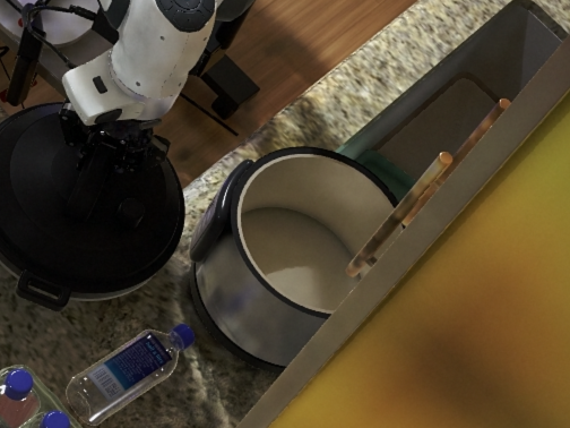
> Find the real distance, not the image one, between the pressure cooker at (x=270, y=345) and the cabinet door at (x=488, y=163). Tell me briefly.
Around 1.15 m, point to point.
> Tell me the distance from the viewpoint to the cabinet door at (x=488, y=163). Tell me briefly.
0.97 m or so.
> is the point at (x=247, y=102) nearer to camera compared to the pressure cooker at (x=270, y=345)
No.
> Give me the depth of the point at (x=19, y=35). Answer in a sentence.
The camera is 2.28 m from the point at (x=19, y=35).
> Guess how far the point at (x=504, y=18) is from the lens. Tell me briefly.
Maybe 2.73 m.
> For this image, determine the depth of the point at (x=172, y=27). Answer in a sentence.
The camera is 1.72 m from the point at (x=172, y=27).
